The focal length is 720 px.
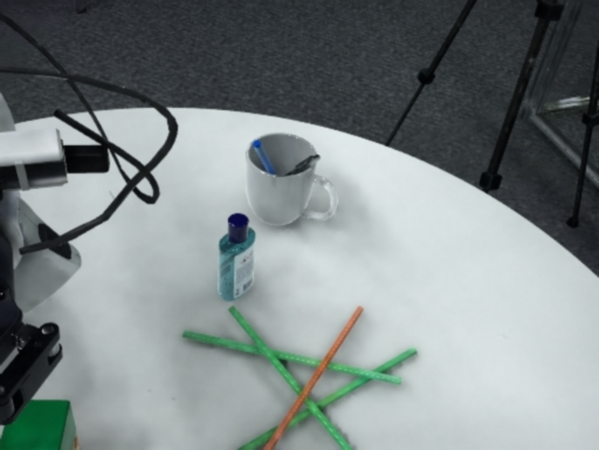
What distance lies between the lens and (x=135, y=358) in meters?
0.783

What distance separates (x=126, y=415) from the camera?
73.2cm

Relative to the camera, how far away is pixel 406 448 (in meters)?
0.734

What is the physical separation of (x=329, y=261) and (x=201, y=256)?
0.162 metres

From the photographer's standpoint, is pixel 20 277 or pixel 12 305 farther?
pixel 20 277

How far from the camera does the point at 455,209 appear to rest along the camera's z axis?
1.010 meters

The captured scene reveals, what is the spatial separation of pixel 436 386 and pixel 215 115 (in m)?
0.555

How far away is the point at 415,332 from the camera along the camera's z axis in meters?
0.844

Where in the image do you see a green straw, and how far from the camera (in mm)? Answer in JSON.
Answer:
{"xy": [231, 342], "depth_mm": 797}

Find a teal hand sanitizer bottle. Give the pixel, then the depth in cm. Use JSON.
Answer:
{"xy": [234, 263], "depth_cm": 80.5}

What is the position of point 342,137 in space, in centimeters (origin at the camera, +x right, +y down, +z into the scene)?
(6.6, -13.5, 110.7)

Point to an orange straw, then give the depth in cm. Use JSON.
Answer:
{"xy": [307, 388], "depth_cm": 74.6}

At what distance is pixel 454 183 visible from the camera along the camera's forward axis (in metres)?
1.051

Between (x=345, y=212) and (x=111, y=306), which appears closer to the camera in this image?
(x=111, y=306)

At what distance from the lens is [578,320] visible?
0.881m

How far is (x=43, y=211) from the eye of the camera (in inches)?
36.70

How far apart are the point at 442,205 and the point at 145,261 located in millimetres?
420

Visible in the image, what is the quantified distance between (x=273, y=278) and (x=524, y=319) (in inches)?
12.27

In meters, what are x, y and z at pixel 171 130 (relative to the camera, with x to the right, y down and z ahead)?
(-0.080, -0.059, 0.450)
